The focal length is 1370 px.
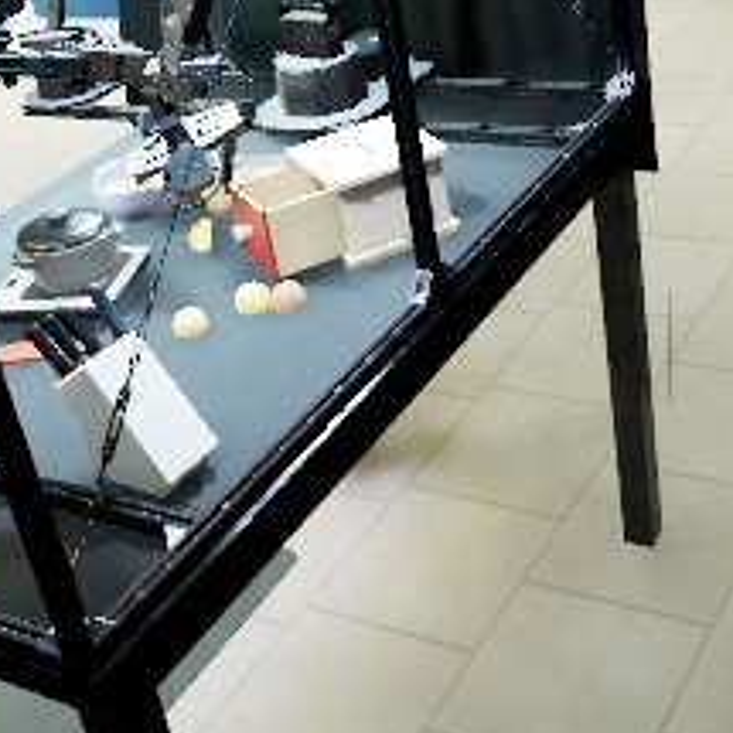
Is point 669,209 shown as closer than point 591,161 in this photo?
No

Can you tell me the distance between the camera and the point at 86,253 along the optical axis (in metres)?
1.583

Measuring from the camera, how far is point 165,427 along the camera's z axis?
4.153ft

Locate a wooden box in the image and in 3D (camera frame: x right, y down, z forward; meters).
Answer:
(352,196), at (-0.016, -0.198, 1.579)

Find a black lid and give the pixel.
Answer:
[56,223]

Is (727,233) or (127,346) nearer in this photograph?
(127,346)

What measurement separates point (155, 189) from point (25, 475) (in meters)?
0.853

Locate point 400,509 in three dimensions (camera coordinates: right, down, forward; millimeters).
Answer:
(60, 254, 2466)

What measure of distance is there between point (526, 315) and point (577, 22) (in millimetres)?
1129

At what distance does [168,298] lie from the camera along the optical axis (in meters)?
1.629

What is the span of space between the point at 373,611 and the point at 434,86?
84.6 centimetres

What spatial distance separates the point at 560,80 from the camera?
198.4 cm

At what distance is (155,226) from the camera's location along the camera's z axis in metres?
1.817

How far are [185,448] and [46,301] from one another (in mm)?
416

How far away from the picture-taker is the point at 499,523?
2388mm

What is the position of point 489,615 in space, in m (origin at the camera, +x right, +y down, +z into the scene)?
(0.194, 0.393, 2.195)

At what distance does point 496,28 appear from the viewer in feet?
6.515

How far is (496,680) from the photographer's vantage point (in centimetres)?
207.3
